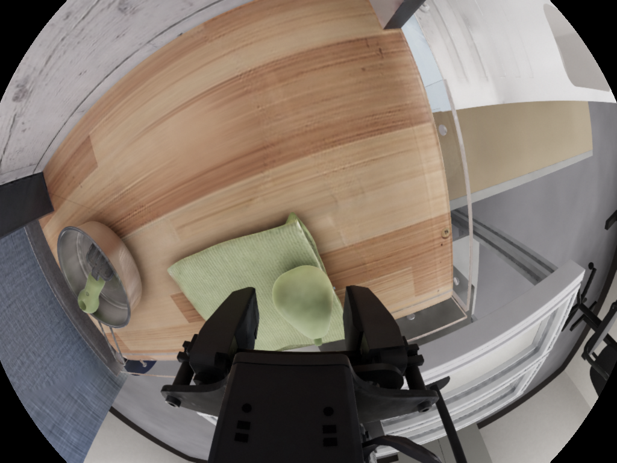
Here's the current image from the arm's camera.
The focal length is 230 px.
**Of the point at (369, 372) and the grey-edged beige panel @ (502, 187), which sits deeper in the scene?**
the grey-edged beige panel @ (502, 187)

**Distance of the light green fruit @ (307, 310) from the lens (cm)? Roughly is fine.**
11 centimeters

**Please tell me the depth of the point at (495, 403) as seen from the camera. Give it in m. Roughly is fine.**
0.32 meters

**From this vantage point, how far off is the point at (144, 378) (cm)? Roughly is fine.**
113 centimeters

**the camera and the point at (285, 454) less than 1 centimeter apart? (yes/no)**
no

